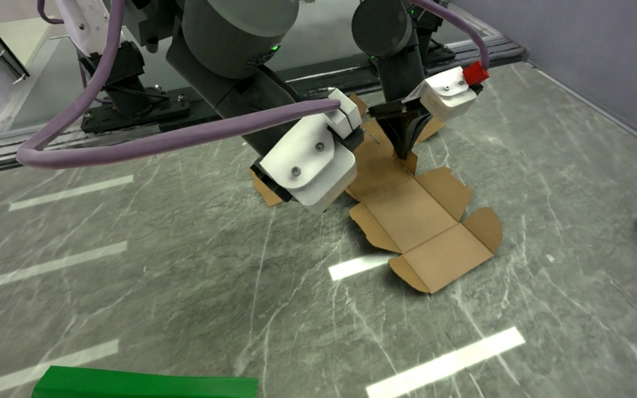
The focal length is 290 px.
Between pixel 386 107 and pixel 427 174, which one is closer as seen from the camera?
pixel 386 107

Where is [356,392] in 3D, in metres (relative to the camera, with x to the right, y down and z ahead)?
(0.039, 0.199, 0.297)

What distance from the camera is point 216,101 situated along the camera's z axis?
224 mm

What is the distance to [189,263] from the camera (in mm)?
391

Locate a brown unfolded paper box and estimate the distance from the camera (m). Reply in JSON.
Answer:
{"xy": [442, 254], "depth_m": 0.382}

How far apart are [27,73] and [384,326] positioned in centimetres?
98.0

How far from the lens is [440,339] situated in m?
0.325

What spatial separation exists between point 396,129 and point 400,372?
32.0 centimetres

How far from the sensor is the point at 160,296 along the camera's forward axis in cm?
36.4

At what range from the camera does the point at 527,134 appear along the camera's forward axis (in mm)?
531

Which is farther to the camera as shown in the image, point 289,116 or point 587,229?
point 587,229

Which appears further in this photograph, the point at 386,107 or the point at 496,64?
the point at 496,64

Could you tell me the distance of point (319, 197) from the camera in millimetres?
166

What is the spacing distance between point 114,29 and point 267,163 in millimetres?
128

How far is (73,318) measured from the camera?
350 mm

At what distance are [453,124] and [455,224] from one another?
239 mm

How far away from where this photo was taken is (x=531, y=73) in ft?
2.154

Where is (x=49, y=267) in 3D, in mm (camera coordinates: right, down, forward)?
(-367, 94, 393)
